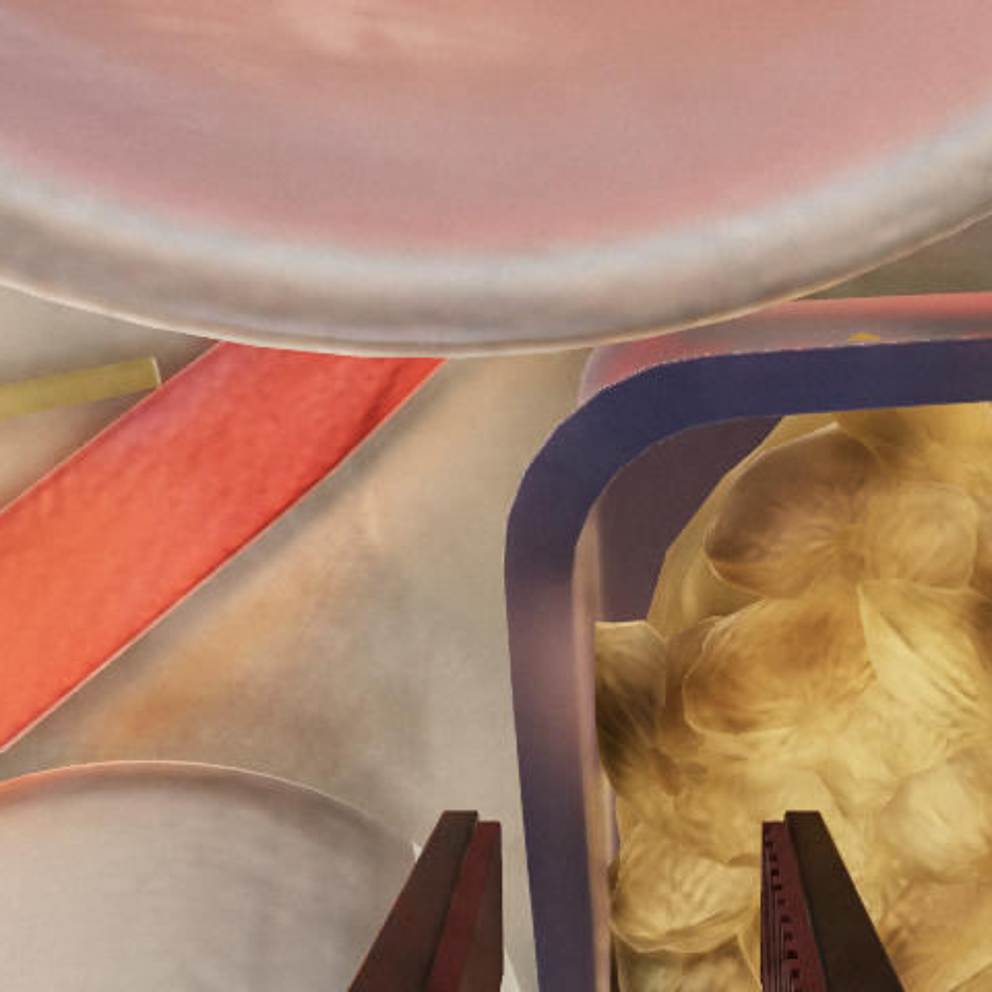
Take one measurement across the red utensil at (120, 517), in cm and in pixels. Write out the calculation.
True size ≈ 3.2 cm
Endpoints: (71, 454), (185, 601)
Size in pixels = √((185 − 71)² + (601 − 454)²) = 186 px
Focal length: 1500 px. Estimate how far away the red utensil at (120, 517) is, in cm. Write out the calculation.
Distance from the camera = focal length × true size / size in pixels = 1500 × 3.2 / 186 = 25.8 cm
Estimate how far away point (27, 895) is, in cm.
23.3
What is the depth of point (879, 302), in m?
0.24
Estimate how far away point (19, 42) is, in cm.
12.3
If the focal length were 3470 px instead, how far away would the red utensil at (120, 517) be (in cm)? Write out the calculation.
Distance from the camera = focal length × true size / size in pixels = 3470 × 3.2 / 186 = 59.7 cm
